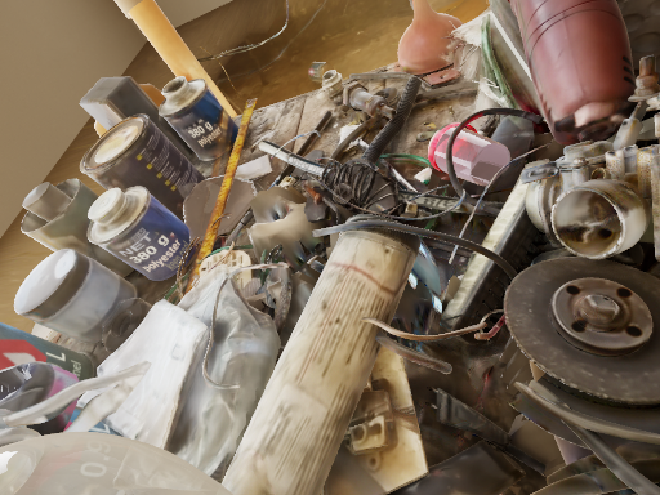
distance camera the capped blue resin can @ [145, 232]
(A) 8.0 cm (B) 14.0 cm (C) 24.6 cm (D) 43.3 cm

D

distance camera the grey jar @ [105, 294]
(A) 21.2 cm (B) 44.2 cm

B

distance camera the surface at [628, 49]
(A) 25.3 cm (B) 39.0 cm

A

distance camera the long beige cylinder @ [316, 382]
(A) 7.2 cm (B) 15.0 cm (C) 21.7 cm (D) 10.4 cm

C

distance camera the surface at [279, 481]
(A) 20.4 cm (B) 12.0 cm

A

distance camera the surface at [84, 105]
(A) 5.7 cm (B) 59.1 cm (C) 12.5 cm (D) 27.1 cm

B

